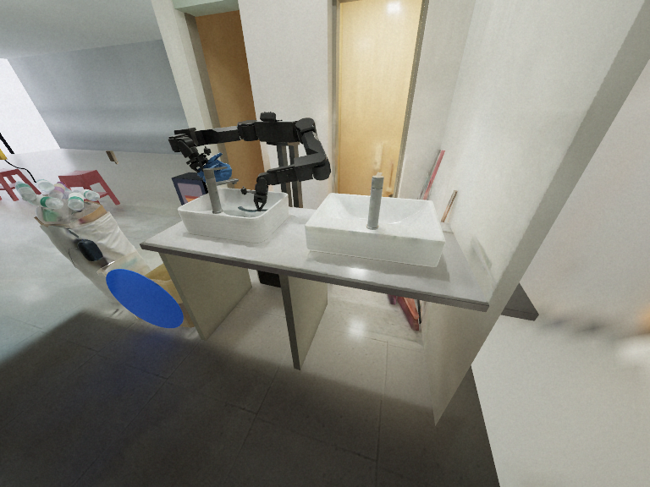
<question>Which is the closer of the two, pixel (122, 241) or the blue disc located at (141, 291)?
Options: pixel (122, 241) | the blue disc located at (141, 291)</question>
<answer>the blue disc located at (141, 291)</answer>
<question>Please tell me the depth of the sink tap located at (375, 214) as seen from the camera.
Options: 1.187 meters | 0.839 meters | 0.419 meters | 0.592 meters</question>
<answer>0.839 meters</answer>
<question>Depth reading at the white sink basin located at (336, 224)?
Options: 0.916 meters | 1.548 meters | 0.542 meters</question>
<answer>0.916 meters</answer>
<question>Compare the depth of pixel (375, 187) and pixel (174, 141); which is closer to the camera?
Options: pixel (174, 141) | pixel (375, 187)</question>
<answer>pixel (375, 187)</answer>
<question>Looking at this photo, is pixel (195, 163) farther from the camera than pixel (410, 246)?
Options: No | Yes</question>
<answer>Yes</answer>
